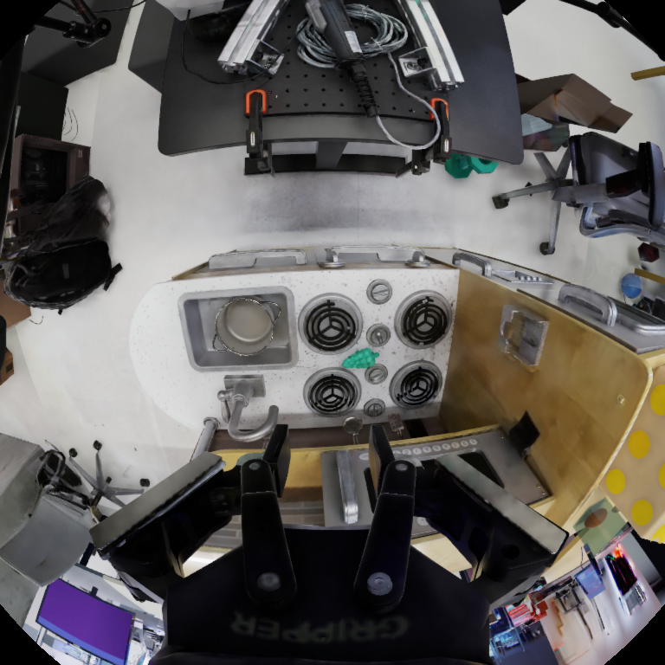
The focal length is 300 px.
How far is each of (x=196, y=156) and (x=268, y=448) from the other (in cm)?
119.0

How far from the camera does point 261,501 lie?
0.079 metres

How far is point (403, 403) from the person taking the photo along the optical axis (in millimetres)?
680

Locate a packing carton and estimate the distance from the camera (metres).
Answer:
(551,96), 0.444 metres

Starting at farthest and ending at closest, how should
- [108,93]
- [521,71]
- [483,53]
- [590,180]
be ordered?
[521,71] → [108,93] → [590,180] → [483,53]

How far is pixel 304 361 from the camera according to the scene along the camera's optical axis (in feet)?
2.095

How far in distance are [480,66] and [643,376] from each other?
0.514m

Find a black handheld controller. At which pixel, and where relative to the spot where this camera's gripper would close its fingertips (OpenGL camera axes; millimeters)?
[337,34], offset (8, 451, -95)

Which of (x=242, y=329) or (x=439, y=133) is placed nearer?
(x=439, y=133)

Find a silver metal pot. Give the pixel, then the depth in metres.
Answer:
[249,329], 0.668 metres

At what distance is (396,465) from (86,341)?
165.8 cm

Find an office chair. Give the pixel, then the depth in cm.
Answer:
(634, 202), 56.5 cm

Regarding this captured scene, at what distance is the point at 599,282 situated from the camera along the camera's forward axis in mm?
1237

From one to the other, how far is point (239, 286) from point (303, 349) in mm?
189

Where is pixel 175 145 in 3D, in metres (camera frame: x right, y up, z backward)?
(-0.236, 0.281, -0.337)

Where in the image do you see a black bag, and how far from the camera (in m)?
(73, 226), 0.716 m

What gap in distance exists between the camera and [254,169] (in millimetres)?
934

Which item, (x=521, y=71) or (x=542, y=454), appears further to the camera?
(x=521, y=71)

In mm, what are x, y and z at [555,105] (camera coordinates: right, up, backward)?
(588, 600, -453)

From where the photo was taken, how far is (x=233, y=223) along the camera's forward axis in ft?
3.397

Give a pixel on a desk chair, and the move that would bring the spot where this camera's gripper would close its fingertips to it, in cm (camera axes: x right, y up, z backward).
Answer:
(76, 513), offset (-146.3, -97.7, -85.5)

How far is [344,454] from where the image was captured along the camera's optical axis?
0.379 m

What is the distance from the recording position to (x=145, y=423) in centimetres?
134.9
